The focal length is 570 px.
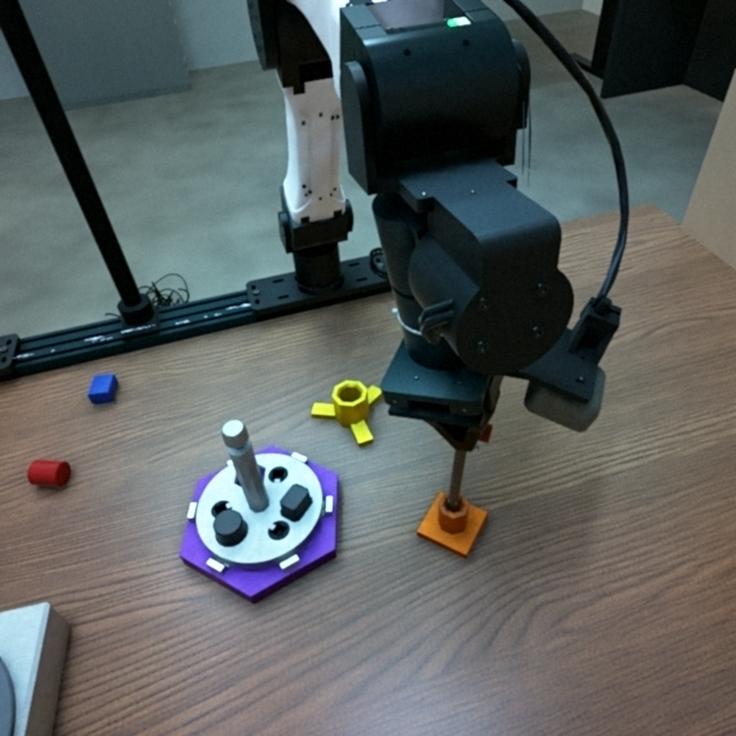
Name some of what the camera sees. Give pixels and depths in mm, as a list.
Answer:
- yellow three-armed collar [350,416]: 615 mm
- stand [444,529]: 521 mm
- black cylinder [231,522]: 497 mm
- silver round plate [250,499]: 508 mm

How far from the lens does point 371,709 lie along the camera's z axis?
1.412 feet

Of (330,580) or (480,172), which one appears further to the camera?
(330,580)

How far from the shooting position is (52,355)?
2.414 ft

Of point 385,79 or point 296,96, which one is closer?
point 385,79

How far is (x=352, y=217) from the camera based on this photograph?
70.6 centimetres

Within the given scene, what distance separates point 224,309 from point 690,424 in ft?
1.893

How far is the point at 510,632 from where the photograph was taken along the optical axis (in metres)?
0.464

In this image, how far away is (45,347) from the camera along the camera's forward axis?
748 mm

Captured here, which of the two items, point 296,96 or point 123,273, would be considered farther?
point 123,273

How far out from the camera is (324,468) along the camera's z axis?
1.879 ft

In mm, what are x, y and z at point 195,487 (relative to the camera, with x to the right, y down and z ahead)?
(-176, 122, 587)

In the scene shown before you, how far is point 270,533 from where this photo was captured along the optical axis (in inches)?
19.93

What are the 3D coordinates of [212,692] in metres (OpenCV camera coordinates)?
(-0.121, 0.252, 0.446)

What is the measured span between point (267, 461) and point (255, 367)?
179 mm

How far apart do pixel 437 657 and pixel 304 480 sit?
0.627ft

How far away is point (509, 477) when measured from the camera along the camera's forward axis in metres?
0.571

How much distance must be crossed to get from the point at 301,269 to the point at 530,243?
0.553 m
